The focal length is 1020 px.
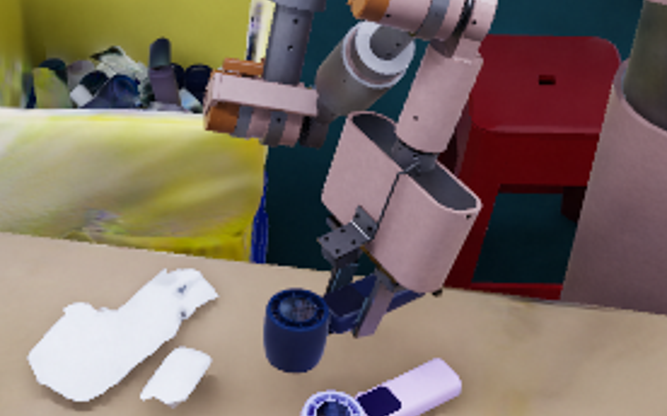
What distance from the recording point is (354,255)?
2.774ft

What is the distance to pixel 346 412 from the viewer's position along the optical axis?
0.868 m

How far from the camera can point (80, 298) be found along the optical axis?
103.4 centimetres

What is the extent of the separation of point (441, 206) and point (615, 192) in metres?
0.407

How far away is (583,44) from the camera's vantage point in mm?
1779

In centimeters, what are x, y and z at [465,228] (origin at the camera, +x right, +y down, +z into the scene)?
(10.2, 1.6, 79.9)

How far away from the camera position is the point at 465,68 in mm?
769

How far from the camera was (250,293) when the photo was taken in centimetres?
104.1

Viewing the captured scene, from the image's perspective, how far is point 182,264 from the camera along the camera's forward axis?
3.511 ft

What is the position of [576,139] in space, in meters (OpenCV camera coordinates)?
(0.380, -0.107, 1.619)

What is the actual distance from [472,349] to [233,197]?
16.39 inches

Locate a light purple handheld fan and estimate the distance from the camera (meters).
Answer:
(412, 390), 0.916 meters

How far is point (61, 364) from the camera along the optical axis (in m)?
0.936

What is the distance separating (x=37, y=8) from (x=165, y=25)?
0.227 meters

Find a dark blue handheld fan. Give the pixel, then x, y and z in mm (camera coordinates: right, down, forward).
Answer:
(283, 325), at (-41, 97, 846)

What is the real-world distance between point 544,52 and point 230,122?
89.4 centimetres
